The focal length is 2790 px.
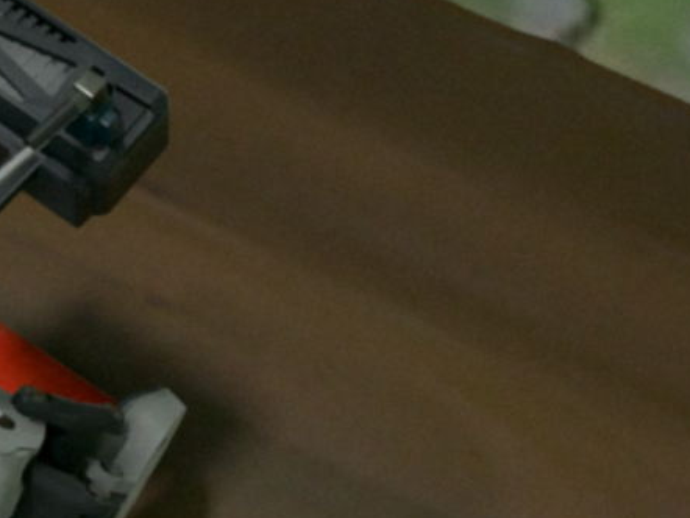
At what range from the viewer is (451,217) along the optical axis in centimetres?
92.7

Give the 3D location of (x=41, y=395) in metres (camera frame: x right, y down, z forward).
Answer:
(-0.085, 0.038, 0.778)

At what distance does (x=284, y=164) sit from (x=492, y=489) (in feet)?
0.44

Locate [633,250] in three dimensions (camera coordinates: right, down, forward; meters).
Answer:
(0.095, -0.003, 0.927)

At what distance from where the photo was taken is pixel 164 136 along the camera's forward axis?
752 millimetres

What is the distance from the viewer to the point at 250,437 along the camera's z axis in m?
0.88

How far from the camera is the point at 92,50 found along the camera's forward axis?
74.0 cm

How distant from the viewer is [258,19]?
95.9 cm

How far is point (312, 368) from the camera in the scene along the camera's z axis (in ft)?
2.94

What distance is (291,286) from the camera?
91.0 cm

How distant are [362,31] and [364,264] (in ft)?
0.30

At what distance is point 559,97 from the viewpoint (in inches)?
37.55

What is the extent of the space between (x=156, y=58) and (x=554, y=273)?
0.505 feet

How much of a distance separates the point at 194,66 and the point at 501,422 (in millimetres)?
165

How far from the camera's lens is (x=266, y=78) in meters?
0.95

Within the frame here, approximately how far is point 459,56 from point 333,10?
0.05 m

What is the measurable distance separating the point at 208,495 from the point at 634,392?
14.2cm

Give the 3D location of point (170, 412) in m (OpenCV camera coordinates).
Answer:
(-0.051, 0.045, 0.813)
